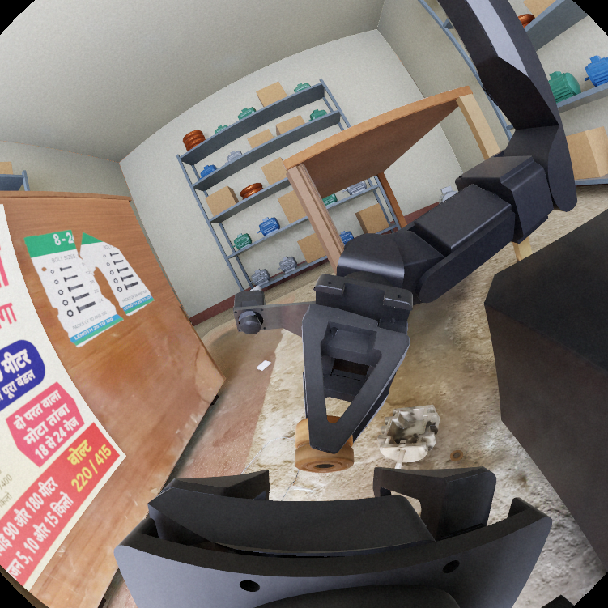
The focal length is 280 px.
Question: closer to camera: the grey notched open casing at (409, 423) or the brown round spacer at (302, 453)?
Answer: the brown round spacer

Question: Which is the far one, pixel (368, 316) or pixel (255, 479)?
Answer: pixel (368, 316)

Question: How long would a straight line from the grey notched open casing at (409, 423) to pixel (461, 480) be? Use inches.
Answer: 18.8 in

